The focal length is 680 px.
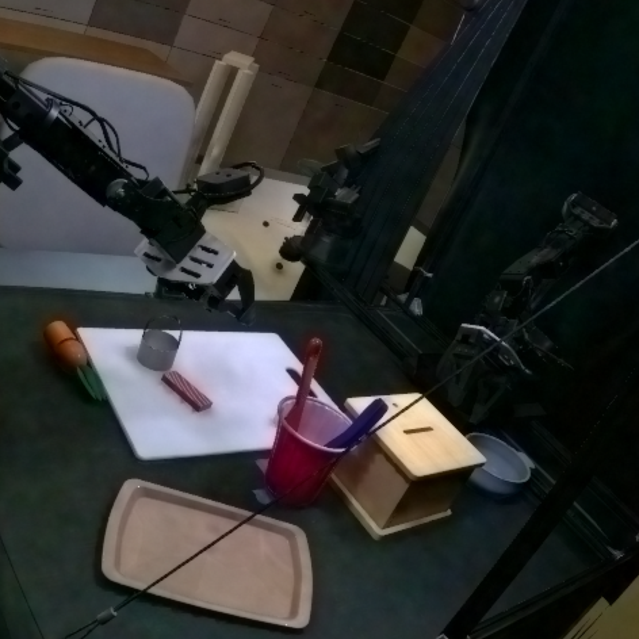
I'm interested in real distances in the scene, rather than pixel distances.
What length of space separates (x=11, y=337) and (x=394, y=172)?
0.892 metres

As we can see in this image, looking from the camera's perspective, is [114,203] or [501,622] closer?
[114,203]

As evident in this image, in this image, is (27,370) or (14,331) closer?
(27,370)

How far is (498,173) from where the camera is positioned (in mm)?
1355

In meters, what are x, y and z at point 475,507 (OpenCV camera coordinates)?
(0.230, 0.276, 0.954)

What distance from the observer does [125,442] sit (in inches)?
31.02

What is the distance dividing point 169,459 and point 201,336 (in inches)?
12.03

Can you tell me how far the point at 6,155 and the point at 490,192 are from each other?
938 mm

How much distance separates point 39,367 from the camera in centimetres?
84.2

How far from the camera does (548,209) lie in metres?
1.289

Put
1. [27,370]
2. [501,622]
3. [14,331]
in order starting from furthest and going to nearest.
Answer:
[14,331], [27,370], [501,622]

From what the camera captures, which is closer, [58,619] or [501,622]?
[58,619]

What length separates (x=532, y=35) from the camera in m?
1.326

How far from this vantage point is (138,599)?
59.6cm

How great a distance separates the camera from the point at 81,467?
72.0cm

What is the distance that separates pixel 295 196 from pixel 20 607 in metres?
0.965

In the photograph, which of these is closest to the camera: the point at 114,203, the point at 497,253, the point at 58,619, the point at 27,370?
the point at 58,619

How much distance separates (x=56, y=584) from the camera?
1.873ft

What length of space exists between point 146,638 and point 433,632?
0.327m

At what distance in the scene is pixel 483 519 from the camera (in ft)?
3.065

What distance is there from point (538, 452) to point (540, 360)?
21.1 cm

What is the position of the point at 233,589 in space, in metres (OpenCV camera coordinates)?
(-0.091, 0.273, 0.649)

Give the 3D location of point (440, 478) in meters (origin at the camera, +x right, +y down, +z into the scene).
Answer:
(0.151, 0.199, 0.821)
